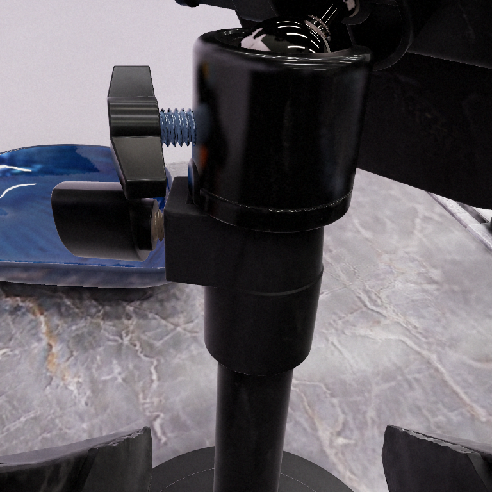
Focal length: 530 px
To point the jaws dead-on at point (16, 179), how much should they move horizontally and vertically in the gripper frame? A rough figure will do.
left 18 cm, down 5 cm
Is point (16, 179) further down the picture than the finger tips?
no
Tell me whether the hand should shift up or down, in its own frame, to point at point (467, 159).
up
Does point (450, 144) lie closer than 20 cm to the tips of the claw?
yes
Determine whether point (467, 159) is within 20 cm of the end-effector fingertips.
yes
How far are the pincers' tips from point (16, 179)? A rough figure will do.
34 cm
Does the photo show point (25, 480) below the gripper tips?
yes
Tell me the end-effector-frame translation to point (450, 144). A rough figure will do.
right 4 cm, up 5 cm, forward 3 cm
